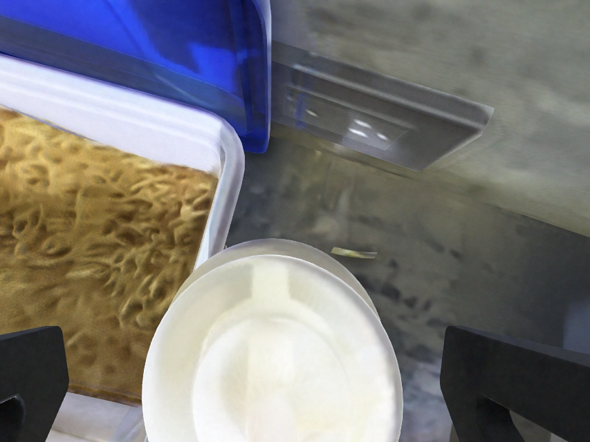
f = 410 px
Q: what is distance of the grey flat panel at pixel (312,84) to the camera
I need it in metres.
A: Approx. 0.189 metres.
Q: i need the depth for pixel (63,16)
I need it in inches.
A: Approx. 7.9 inches.
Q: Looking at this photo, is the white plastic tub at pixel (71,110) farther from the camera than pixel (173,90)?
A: No.
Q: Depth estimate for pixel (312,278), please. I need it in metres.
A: Approx. 0.083 metres.
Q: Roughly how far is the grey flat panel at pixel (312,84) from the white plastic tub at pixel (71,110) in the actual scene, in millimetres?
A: Approx. 129 millimetres.
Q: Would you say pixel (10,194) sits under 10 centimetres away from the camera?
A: No.
